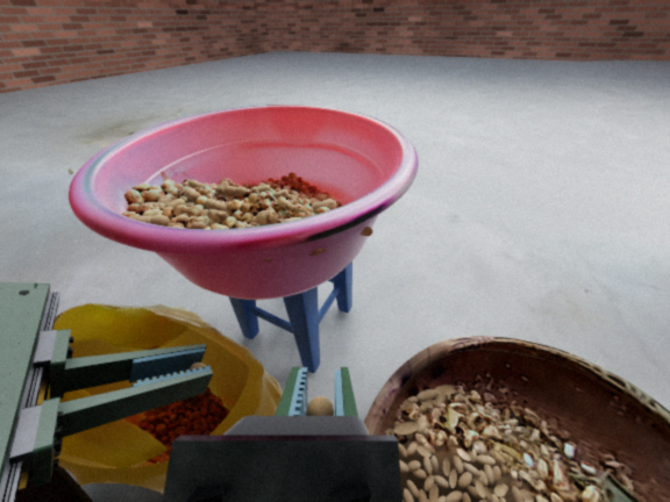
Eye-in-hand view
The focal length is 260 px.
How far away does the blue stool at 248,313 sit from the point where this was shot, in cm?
Maybe 53.6 cm.
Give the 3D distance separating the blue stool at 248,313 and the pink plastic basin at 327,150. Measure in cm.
Close to 36.3 cm.
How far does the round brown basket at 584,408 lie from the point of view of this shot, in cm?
Maybe 45.2 cm.
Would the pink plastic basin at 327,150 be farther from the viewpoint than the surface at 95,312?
Yes.
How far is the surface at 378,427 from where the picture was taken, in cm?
About 38.4 cm from the camera.
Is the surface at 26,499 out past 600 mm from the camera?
No.
